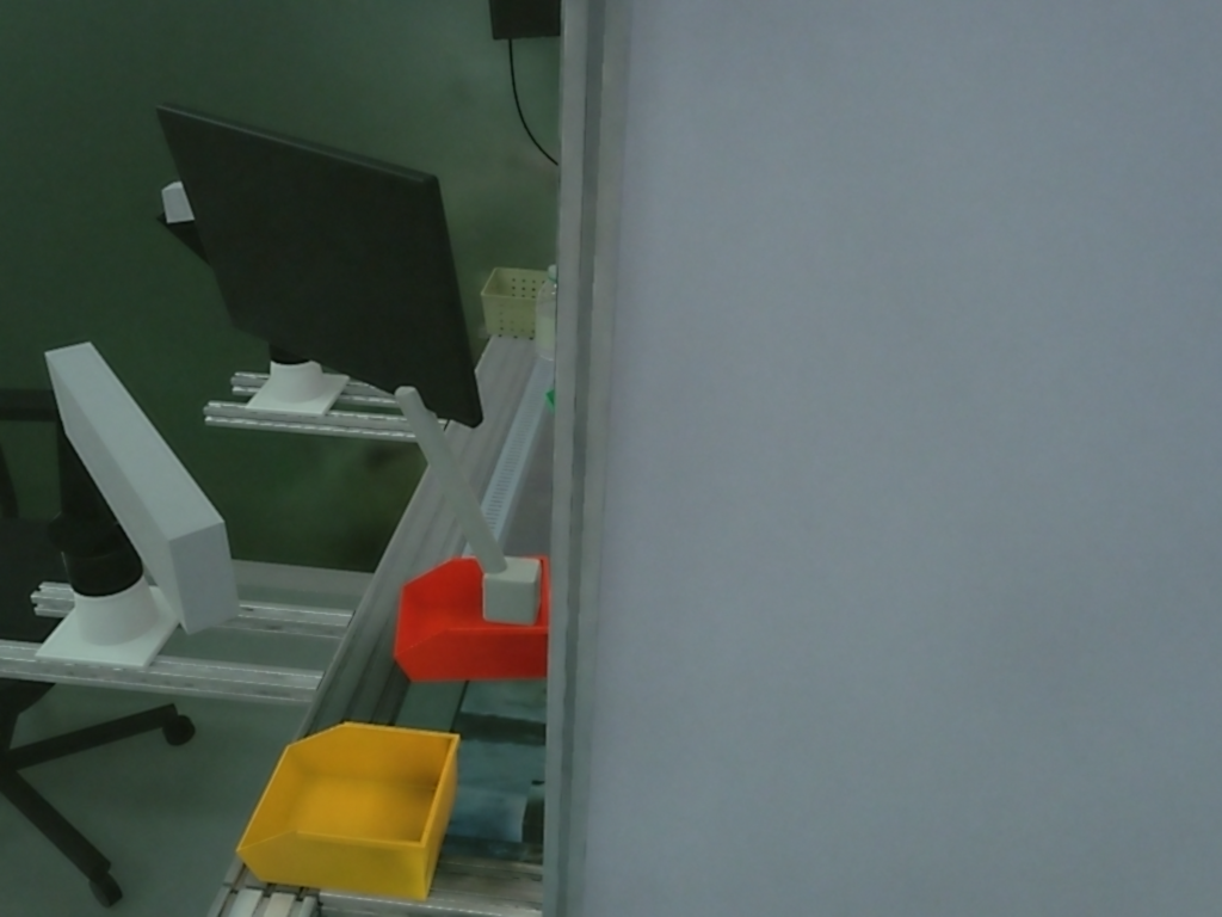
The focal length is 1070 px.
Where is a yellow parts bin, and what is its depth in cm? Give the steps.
Position in the image: (389, 837)
Edge pixels: (262, 796), (448, 818)
Size in the image = √((448 − 262)² + (818 − 796)²) = 187 px
Physical size ≈ 17.6 cm
Depth = focal length × physical size ÷ size in the image = 1070 × 17.6 ÷ 187 = 100.7 cm
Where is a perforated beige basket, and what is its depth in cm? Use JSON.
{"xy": [512, 322], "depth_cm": 206.6}
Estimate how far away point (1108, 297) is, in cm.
57.1
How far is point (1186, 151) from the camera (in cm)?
53.0
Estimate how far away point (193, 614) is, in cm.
82.8
